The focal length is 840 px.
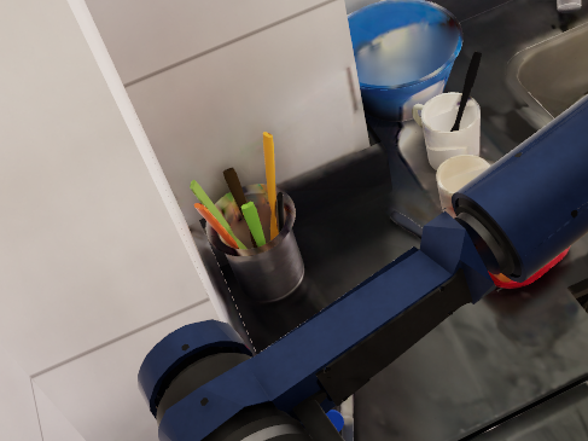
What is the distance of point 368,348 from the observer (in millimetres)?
424

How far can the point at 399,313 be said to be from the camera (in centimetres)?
42.3

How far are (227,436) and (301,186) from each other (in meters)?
0.83

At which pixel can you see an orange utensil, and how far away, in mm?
[228, 238], 1105 mm

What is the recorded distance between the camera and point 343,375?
0.43 m

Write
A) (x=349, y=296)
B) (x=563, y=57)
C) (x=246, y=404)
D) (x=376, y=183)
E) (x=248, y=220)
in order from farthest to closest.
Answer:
1. (x=563, y=57)
2. (x=376, y=183)
3. (x=248, y=220)
4. (x=349, y=296)
5. (x=246, y=404)

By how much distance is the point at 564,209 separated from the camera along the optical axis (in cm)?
42.7

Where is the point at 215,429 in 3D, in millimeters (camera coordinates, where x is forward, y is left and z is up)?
(402, 38, -100)

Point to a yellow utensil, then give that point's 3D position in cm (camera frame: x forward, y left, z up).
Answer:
(269,168), at (111.8, 3.2, 6.9)

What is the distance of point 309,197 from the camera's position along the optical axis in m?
1.24

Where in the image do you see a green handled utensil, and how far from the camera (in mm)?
(255, 224), 1068 mm

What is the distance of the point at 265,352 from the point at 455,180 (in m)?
0.87

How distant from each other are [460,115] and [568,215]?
856 mm

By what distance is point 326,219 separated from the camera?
4.209ft

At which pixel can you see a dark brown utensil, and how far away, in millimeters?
(234, 180), 1146 millimeters

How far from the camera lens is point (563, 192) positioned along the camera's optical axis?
427 mm

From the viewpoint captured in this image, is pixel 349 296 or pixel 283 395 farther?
pixel 349 296

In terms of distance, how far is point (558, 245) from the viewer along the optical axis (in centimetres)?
43.5

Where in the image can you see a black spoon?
[463,103]

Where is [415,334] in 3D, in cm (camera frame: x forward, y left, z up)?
(44.0, -6.4, -5.9)

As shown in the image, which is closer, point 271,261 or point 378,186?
point 271,261

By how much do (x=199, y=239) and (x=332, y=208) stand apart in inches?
8.43
